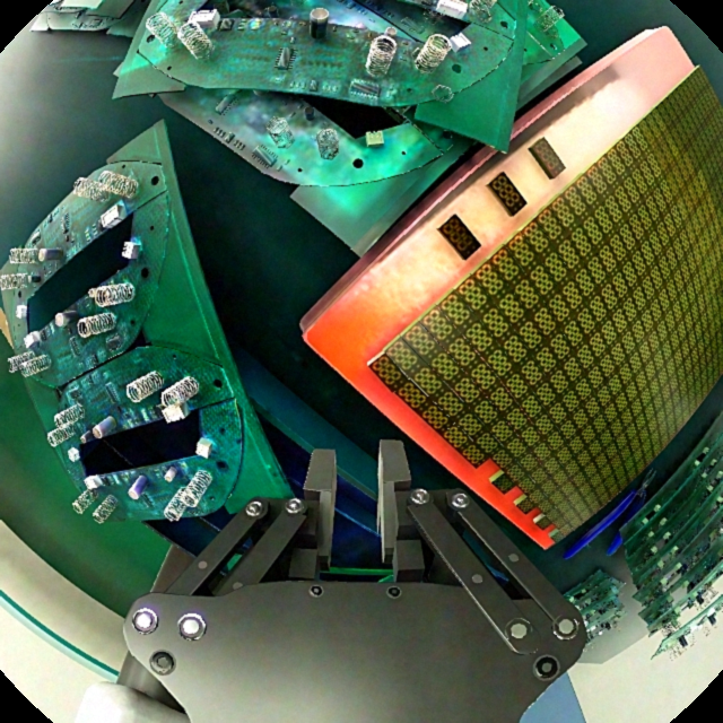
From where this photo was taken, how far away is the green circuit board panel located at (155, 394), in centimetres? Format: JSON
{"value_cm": 13.5}
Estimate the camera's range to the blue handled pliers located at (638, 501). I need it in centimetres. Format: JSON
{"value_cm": 24.6}
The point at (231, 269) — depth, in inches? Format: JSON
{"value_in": 6.3}
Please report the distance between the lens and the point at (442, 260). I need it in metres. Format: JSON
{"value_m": 0.139}
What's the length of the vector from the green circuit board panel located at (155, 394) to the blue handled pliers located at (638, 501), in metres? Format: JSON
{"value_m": 0.442}
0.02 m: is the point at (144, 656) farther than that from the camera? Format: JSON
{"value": true}
